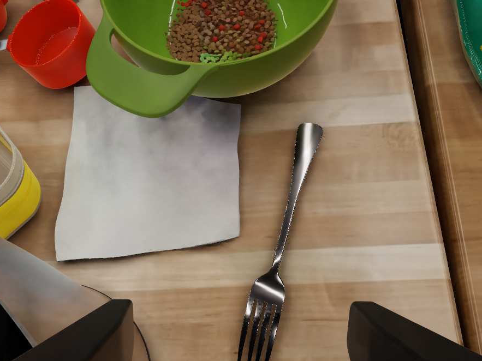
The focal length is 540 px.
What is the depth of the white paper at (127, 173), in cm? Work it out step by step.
Actual size ≈ 14.5 cm
Edge pixels: (64, 173), (238, 175)
Size in pixels = sqrt((238 - 64)^2 + (175 - 173)^2) = 174 px
Depth = focal length * actual size / size in pixels = 540 * 14.5 / 174 = 45.0 cm
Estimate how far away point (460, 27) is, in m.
0.439
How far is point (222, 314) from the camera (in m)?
0.393
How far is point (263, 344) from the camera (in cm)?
38.1
